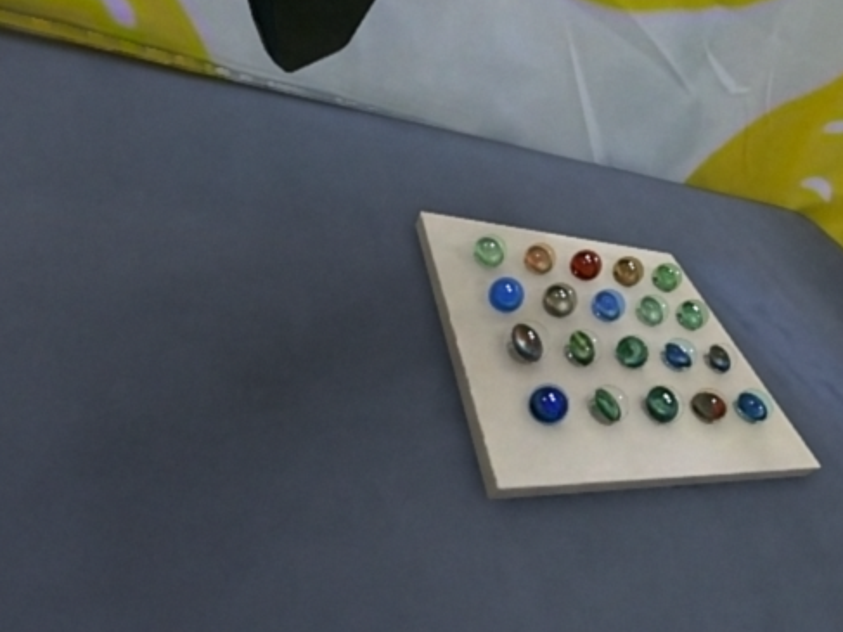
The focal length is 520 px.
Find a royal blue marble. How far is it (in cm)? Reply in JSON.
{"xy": [546, 409], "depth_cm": 16.0}
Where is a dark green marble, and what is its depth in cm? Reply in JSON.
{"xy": [606, 400], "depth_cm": 17.1}
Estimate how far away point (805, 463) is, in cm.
20.1
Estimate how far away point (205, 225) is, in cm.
18.1
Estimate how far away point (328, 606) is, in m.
0.116
